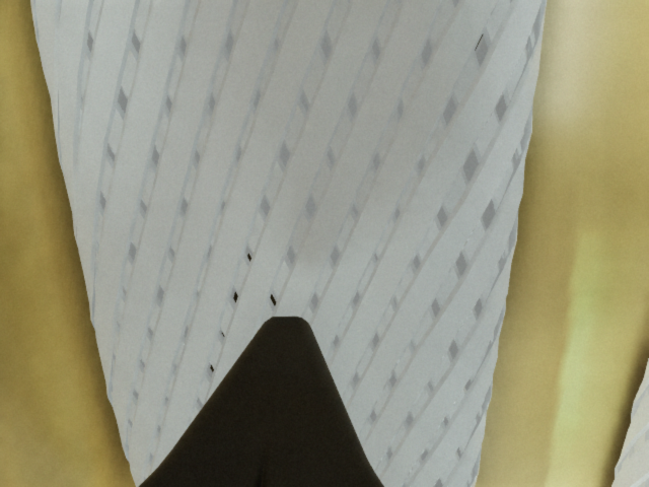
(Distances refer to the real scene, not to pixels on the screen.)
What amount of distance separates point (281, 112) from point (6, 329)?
0.157 feet

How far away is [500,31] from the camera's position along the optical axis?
80 millimetres

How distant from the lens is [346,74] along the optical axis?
0.276ft

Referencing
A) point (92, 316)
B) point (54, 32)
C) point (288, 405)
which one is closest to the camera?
point (288, 405)

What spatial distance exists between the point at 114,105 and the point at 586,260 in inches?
2.66

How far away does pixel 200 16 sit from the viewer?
0.271 ft

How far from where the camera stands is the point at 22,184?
0.316ft

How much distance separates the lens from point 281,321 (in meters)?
0.081

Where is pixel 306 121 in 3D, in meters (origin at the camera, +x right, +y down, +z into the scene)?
(-0.002, -0.014, 0.087)

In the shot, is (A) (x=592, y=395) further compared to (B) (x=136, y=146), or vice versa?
(A) (x=592, y=395)

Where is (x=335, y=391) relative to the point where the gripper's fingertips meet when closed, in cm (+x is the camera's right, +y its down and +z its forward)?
(0.5, -0.1, -2.3)

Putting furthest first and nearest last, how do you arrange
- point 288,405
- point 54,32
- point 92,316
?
1. point 92,316
2. point 54,32
3. point 288,405

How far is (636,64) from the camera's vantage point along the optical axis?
90 mm

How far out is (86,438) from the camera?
12.3cm

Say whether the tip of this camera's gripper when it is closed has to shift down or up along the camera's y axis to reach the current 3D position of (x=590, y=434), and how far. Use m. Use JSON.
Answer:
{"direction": "down", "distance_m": 0.018}

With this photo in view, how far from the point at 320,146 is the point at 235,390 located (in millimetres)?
36

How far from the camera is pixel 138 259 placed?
0.101 metres

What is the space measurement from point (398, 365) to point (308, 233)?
2.5cm

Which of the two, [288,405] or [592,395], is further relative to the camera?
[592,395]

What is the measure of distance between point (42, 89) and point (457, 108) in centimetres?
5.4

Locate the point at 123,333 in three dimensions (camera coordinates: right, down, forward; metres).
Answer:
(-0.030, 0.013, 0.108)

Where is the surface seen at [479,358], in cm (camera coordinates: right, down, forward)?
(2.2, 1.6, 10.4)

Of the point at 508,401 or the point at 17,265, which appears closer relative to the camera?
the point at 17,265

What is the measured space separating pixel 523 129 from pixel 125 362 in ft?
0.219

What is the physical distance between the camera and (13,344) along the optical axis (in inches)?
3.96

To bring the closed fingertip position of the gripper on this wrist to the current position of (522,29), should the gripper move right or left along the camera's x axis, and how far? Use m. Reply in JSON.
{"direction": "right", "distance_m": 0.026}

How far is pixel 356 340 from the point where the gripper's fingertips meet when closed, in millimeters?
17
